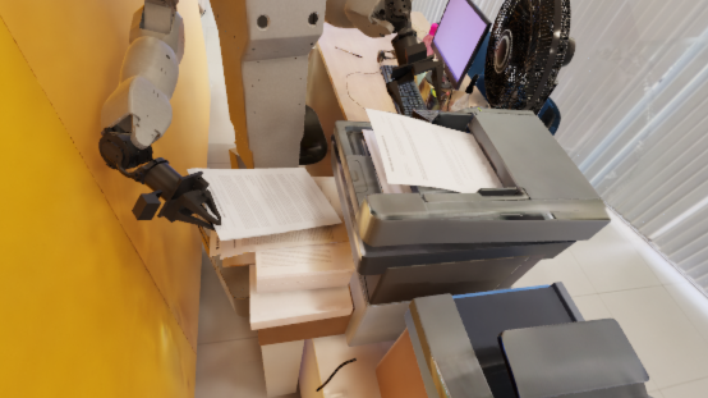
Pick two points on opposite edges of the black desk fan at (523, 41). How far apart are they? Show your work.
True size ≈ 37.3 cm
Endpoints: (489, 35), (575, 50)
Size in the image = √((575 - 489)² + (50 - 35)²) = 87 px
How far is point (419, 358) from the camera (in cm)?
63.2
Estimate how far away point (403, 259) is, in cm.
62.1
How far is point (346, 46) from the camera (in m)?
1.87
